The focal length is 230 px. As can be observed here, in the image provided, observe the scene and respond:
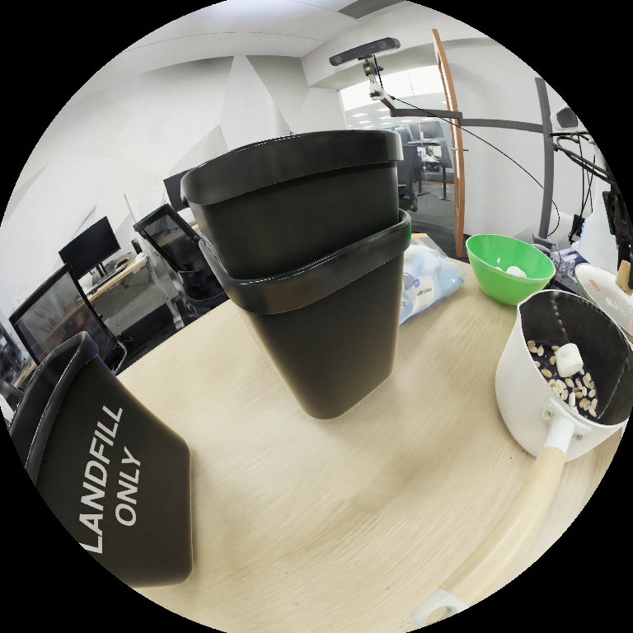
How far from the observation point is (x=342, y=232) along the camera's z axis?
0.099 meters

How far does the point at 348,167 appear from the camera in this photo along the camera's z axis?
84 millimetres

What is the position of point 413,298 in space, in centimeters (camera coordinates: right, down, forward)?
(11.0, -2.0, 24.2)

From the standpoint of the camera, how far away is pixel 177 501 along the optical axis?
0.122 m

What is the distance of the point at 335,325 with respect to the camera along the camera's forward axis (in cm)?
12.2

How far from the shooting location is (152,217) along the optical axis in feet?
2.422

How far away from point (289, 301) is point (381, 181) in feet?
0.248

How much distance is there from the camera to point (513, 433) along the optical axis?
0.129 metres

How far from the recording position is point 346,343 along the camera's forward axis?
0.443 ft

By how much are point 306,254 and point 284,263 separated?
0.033 ft

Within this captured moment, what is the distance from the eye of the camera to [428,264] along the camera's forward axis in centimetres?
27.1

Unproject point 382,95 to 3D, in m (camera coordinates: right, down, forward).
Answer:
(0.143, -0.478, 0.307)

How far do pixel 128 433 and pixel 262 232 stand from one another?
0.173 m

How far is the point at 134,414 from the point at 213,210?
167 mm

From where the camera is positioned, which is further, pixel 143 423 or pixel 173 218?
pixel 173 218

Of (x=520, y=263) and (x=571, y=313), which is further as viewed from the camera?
(x=520, y=263)

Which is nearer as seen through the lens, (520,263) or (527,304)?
(527,304)
